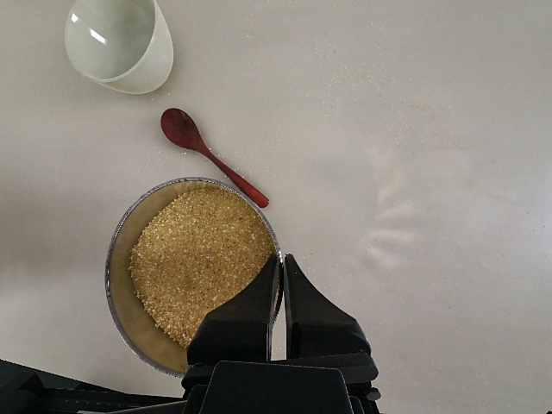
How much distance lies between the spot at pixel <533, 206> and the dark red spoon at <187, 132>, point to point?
15.9 in

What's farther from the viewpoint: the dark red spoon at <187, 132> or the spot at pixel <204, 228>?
the dark red spoon at <187, 132>

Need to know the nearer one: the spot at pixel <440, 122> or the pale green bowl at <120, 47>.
the spot at pixel <440, 122>

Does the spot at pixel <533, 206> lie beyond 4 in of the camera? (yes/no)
yes

